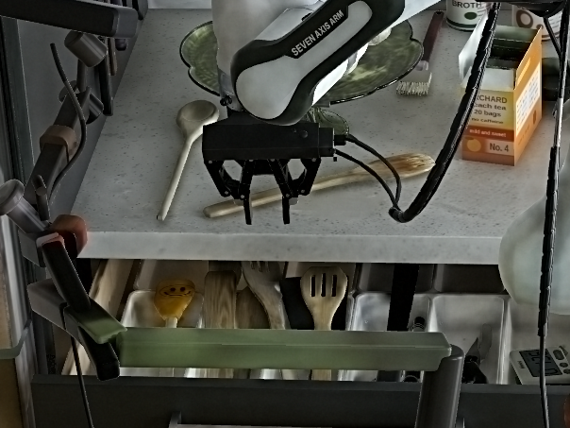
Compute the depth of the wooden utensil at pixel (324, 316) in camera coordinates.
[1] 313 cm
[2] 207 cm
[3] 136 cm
[1] 313 cm
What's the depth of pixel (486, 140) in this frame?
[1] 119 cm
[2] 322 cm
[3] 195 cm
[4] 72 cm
[2] 322 cm
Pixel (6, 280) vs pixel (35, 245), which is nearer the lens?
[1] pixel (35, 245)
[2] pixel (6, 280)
[1] pixel (35, 245)
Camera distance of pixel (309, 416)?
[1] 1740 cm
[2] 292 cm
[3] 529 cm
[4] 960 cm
[2] 292 cm
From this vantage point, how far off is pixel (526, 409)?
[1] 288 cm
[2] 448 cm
[1] 288 cm
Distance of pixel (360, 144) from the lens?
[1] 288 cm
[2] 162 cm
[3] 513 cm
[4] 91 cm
[1] 288 cm
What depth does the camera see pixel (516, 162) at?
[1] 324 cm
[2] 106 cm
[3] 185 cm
[1] 324 cm
